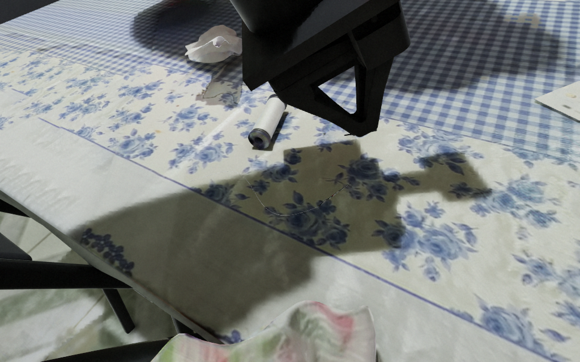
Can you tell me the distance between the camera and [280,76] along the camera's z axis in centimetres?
14.5

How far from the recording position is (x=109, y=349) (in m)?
0.224

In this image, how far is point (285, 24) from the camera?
12.4 cm

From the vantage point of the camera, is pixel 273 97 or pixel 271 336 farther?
pixel 273 97

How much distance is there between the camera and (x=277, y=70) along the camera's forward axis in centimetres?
11.4

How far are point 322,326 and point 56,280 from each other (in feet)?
1.312

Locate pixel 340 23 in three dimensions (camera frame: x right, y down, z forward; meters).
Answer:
(0.018, -0.056, 0.103)

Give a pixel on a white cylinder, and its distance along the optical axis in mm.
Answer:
(266, 128), 259 mm

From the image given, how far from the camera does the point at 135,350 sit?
23.8cm

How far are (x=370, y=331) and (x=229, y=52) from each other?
0.356 meters

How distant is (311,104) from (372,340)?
0.122 m

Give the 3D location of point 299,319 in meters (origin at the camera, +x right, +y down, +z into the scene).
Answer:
(0.004, 0.059, 0.123)

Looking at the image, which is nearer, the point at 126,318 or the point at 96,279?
the point at 96,279

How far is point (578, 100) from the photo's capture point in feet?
0.835

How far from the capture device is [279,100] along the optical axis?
0.935 ft

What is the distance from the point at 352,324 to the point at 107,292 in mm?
951

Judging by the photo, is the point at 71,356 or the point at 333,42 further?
the point at 71,356

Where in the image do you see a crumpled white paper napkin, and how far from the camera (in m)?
(220, 40), 0.290 m

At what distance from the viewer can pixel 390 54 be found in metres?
0.117
